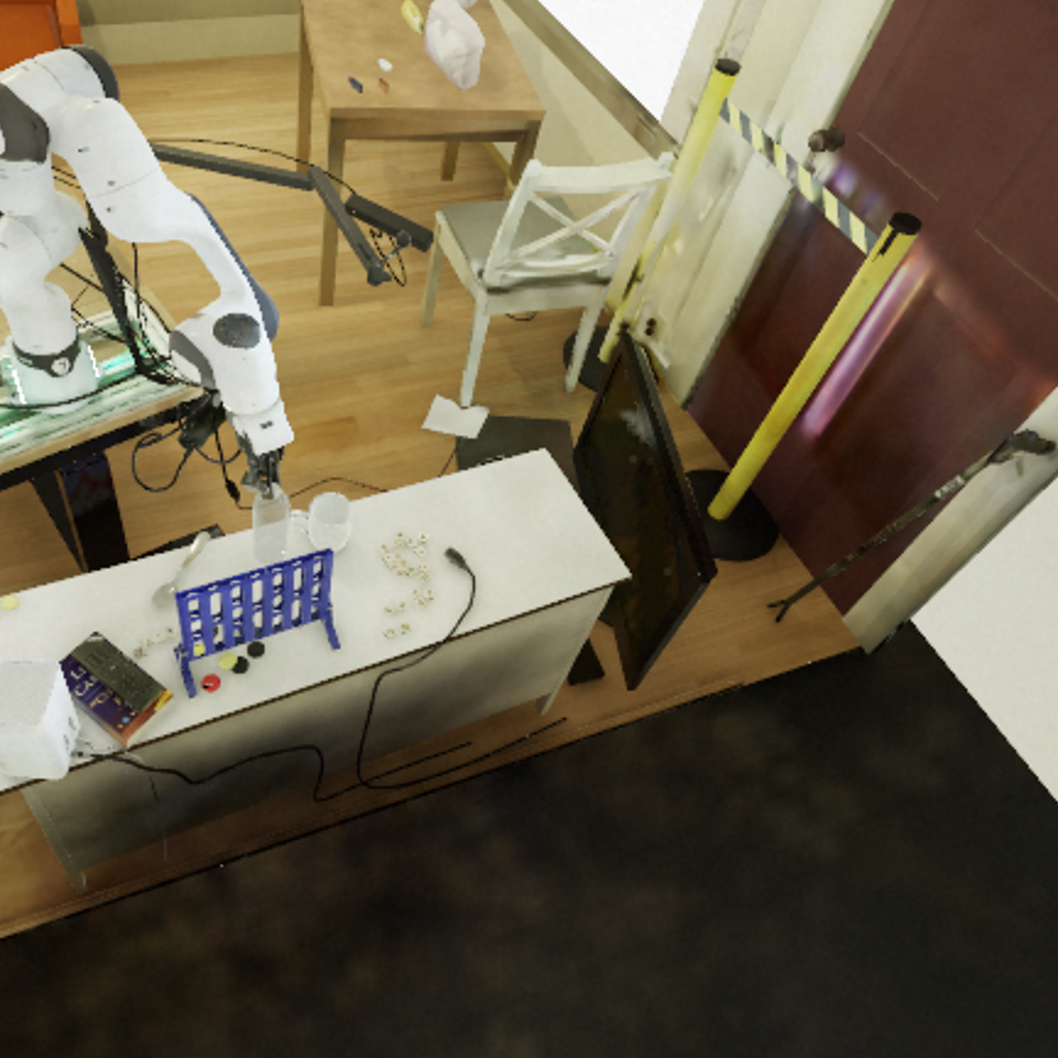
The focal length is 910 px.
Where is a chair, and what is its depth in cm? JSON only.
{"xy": [527, 273], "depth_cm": 256.8}
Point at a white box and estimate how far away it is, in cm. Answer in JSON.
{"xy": [23, 691], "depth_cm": 132.5}
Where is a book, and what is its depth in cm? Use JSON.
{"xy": [74, 674], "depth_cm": 153.7}
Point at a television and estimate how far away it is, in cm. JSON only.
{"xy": [642, 478], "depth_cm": 226.5}
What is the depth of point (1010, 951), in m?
2.06
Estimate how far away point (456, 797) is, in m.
2.14
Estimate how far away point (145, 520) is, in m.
2.54
